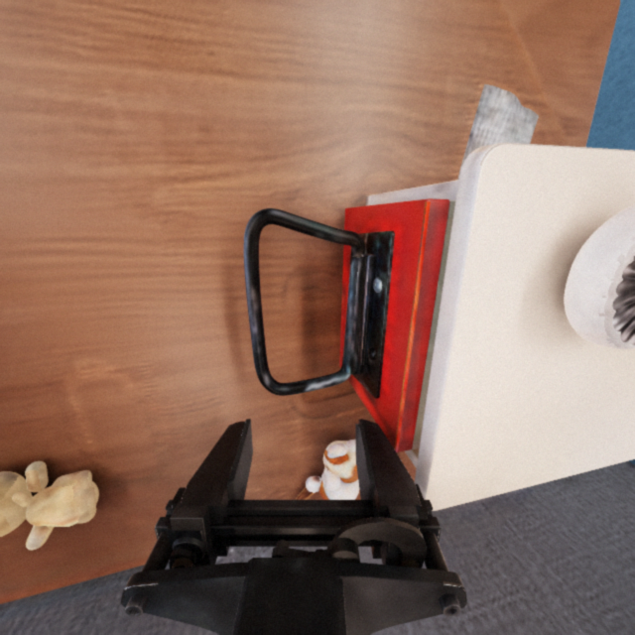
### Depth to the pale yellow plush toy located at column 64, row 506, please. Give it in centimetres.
~17.4 centimetres

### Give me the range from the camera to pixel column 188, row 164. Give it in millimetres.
~150 millimetres

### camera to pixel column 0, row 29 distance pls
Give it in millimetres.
~119 millimetres

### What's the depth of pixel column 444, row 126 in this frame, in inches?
~6.9 inches

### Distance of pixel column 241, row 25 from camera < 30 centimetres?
yes

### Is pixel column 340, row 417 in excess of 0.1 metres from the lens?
yes

